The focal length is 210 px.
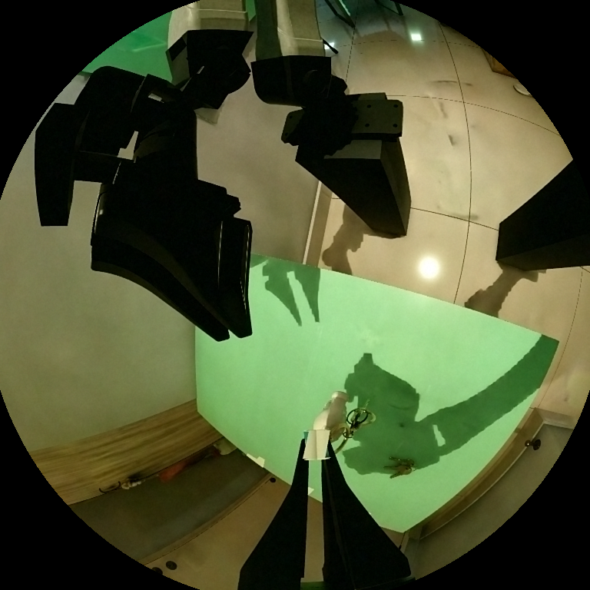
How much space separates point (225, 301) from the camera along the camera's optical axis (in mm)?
133

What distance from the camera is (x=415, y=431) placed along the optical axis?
22.4 centimetres

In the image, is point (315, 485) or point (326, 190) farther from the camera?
point (326, 190)

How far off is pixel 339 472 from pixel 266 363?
302mm

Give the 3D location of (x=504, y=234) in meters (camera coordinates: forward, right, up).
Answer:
(0.438, 0.685, 0.197)

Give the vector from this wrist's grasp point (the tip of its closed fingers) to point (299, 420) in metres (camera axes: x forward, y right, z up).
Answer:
(0.239, -0.002, -0.143)

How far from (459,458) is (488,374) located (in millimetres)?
145

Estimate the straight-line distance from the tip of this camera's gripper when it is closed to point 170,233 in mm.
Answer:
134

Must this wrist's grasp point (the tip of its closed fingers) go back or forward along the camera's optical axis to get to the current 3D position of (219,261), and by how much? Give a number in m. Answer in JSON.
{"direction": "forward", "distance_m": 0.034}

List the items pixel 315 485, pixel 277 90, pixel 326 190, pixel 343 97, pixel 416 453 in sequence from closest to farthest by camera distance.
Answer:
pixel 277 90
pixel 343 97
pixel 416 453
pixel 315 485
pixel 326 190

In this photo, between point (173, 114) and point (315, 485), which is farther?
point (315, 485)

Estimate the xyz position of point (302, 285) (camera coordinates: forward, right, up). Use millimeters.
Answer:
(307, 10, 14)

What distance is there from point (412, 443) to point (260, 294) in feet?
1.11

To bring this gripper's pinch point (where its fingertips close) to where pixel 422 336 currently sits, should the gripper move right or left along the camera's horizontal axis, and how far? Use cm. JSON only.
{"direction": "right", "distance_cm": 14.1}

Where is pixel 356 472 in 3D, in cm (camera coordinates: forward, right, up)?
(27.5, 10.8, -31.5)

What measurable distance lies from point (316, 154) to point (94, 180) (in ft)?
0.97

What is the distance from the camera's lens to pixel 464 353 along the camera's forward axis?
0.627 feet

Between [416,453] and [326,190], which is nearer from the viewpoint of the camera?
[416,453]

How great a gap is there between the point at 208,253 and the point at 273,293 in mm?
212

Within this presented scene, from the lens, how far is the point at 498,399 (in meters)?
0.16

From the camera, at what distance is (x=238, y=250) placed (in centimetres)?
14.6

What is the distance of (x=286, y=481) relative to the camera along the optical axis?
1.213 ft

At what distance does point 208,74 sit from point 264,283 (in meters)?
0.29

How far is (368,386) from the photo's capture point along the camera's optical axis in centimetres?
26.2

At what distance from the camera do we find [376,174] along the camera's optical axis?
0.28 metres

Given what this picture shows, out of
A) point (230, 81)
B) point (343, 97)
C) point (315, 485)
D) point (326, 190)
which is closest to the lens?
point (230, 81)

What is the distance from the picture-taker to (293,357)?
0.33 m
